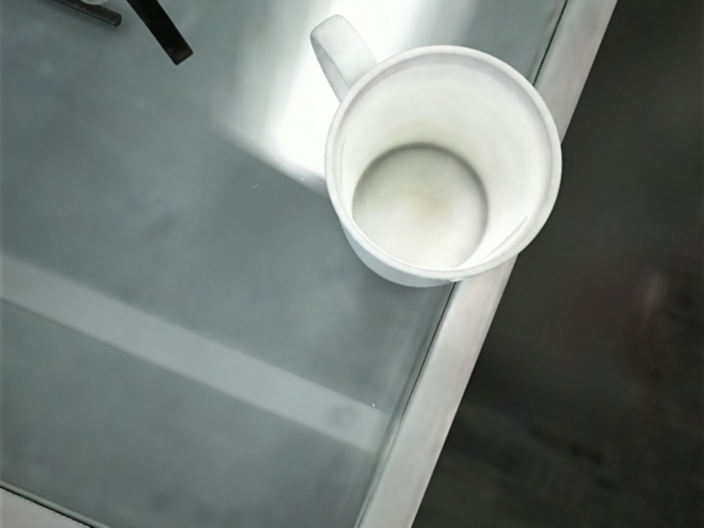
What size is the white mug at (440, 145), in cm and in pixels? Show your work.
True size ~ 9.1 cm
Opposite edges: (430, 45), (455, 281)
Apparent size = sqrt((455 - 430)**2 + (281 - 45)**2) = 237 px
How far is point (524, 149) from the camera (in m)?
0.29
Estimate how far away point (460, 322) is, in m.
0.37
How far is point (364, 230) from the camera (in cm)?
36.7
